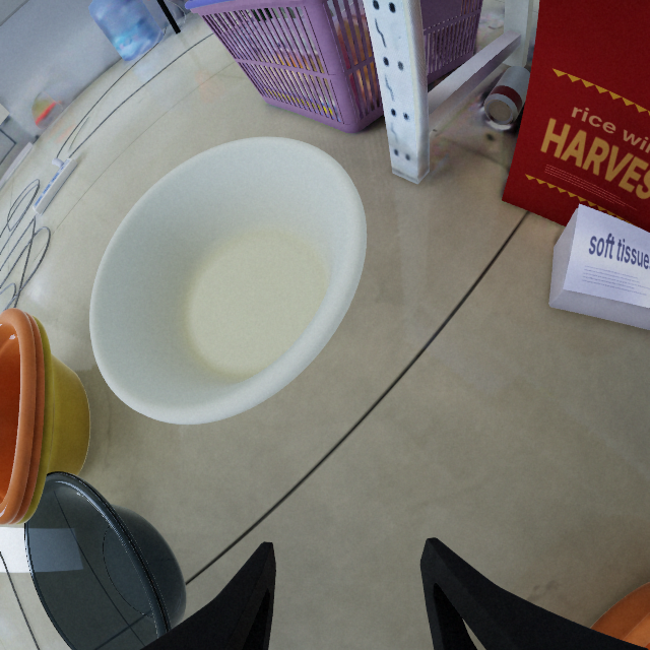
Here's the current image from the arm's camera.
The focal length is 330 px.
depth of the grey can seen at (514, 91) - 33 cm.
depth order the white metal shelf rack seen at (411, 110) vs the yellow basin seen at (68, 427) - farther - The yellow basin.
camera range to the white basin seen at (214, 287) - 38 cm.
